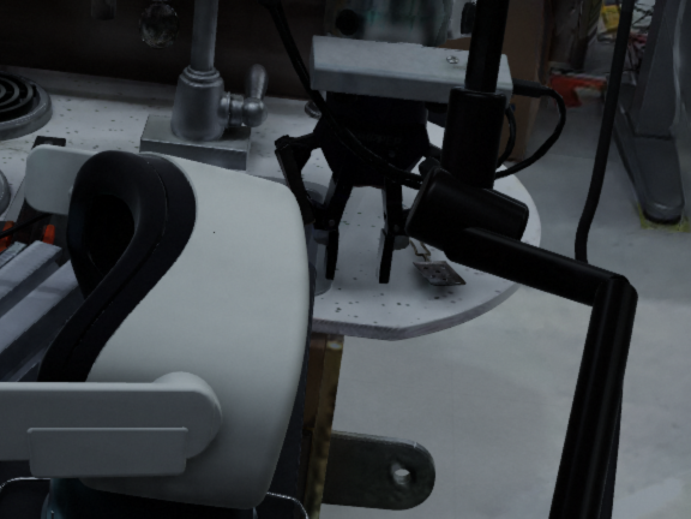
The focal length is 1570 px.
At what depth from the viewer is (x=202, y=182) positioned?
2.094ft

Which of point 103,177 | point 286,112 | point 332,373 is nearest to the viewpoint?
point 103,177

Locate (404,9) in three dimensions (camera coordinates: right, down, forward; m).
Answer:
(0.040, -0.169, 1.059)

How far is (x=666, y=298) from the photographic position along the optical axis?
2383 millimetres

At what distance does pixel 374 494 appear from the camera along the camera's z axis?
4.022 feet

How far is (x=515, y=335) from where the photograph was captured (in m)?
2.24

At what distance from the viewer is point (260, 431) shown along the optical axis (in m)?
0.56

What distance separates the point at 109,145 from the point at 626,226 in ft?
4.65

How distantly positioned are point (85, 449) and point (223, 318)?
6.7cm

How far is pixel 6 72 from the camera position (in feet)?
4.61

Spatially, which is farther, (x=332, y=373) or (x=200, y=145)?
(x=200, y=145)

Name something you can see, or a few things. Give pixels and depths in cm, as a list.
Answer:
- perforated metal plate (442, 264): 120.7 cm
- round utensil (151, 29): 137.3 cm
- tap lever (253, 105): 131.0 cm
- white vr headset (136, 357): 54.6 cm
- tap spout (200, 43): 128.2 cm

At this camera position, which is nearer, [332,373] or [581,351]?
[332,373]

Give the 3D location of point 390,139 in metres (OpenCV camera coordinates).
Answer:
(0.032, -0.085, 1.121)

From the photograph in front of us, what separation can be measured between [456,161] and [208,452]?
18.8cm

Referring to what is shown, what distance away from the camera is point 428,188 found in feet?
2.20

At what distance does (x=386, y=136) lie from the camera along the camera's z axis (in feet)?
3.67

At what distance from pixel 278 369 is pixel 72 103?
881mm
